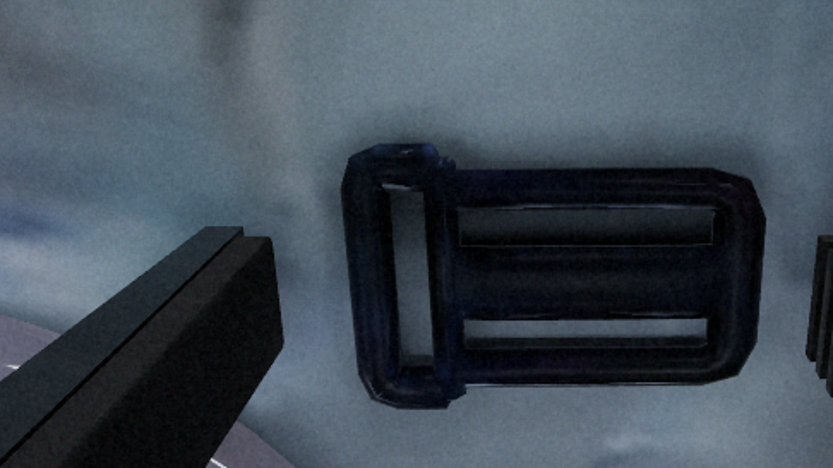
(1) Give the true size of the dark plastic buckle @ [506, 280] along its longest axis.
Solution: about 4 centimetres
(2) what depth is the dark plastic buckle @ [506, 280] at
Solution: about 11 centimetres
